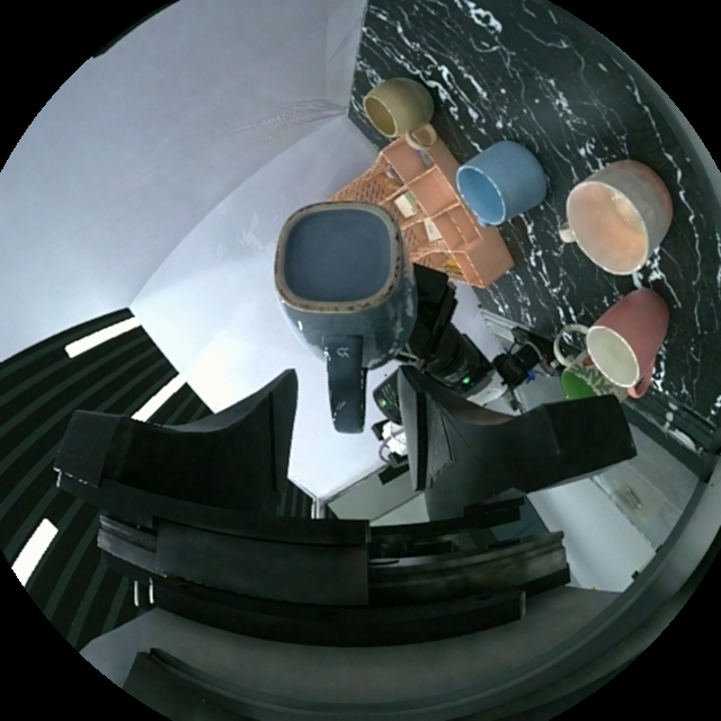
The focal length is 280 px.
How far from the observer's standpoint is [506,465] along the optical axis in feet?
0.156

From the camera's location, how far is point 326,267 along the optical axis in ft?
0.284

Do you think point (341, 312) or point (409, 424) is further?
point (409, 424)

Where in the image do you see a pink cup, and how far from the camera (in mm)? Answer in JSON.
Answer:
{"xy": [630, 329], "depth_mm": 185}

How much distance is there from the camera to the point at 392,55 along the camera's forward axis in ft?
0.831

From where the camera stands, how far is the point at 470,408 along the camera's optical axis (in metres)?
0.085

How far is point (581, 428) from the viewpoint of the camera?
3.4 centimetres

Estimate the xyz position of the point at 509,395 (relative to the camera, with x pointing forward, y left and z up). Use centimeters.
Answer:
(109.8, -65.2, -15.5)

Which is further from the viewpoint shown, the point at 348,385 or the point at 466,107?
the point at 466,107

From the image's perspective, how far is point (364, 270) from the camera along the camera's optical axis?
0.281 feet

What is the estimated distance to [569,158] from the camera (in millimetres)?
192

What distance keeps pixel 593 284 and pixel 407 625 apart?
1.489 ft

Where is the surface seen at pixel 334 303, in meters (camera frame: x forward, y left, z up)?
(0.082, 0.008, 0.017)

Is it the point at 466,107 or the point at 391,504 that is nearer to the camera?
the point at 466,107

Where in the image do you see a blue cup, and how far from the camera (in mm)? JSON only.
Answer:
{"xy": [484, 178], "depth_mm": 325}

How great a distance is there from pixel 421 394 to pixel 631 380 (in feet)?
0.968

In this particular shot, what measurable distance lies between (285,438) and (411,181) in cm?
50.0

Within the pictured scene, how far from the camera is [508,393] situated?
1.093 m

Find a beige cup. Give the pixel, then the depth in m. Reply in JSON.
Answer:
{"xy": [412, 108], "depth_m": 0.284}

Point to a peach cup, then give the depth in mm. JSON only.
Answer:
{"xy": [624, 232], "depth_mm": 174}

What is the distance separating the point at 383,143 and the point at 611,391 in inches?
28.01
